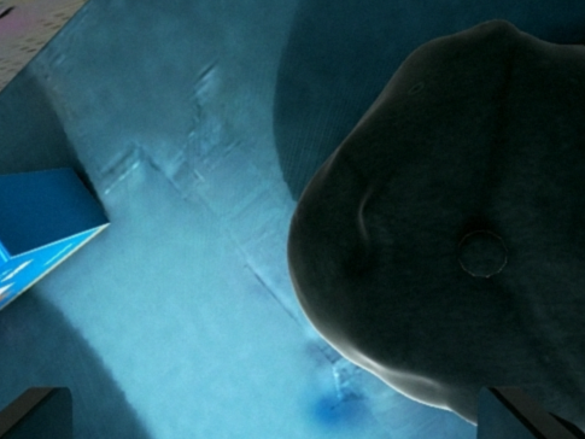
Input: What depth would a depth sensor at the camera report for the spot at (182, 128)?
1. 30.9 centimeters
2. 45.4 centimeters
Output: 1
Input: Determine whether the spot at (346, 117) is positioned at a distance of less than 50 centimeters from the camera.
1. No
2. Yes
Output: 2
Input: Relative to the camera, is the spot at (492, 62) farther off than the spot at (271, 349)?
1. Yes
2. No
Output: 2
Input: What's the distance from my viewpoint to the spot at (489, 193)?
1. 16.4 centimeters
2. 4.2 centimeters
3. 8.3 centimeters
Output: 1
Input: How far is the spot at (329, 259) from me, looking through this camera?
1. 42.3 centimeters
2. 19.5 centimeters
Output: 2
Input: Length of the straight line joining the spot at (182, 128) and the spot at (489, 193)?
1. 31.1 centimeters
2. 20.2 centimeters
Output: 2
